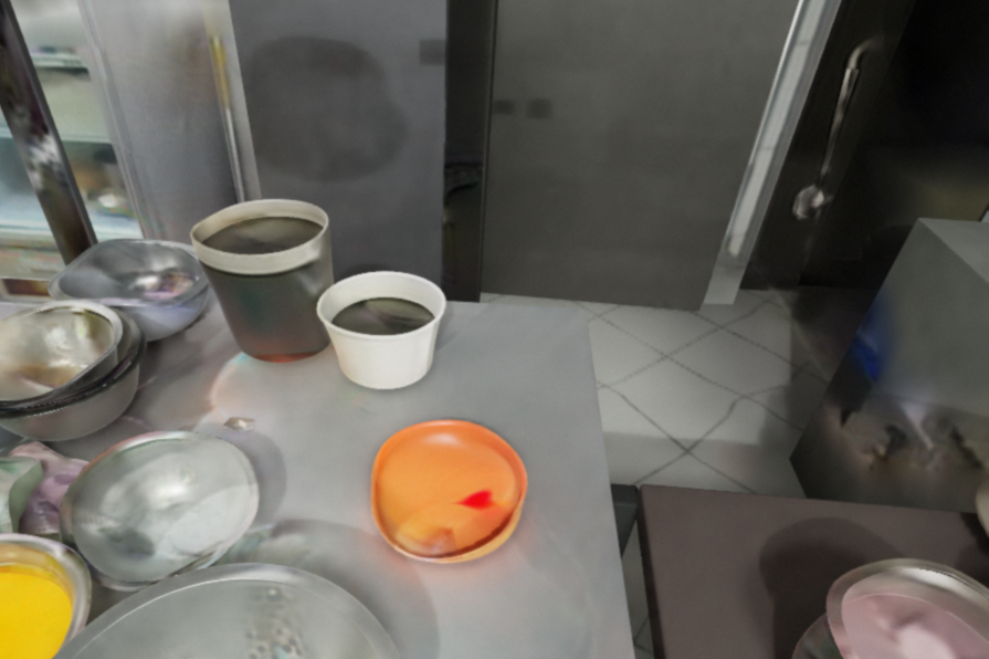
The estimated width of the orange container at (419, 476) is 0.142 m.
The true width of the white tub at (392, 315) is 0.120 m.
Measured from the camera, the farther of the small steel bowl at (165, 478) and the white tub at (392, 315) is the white tub.
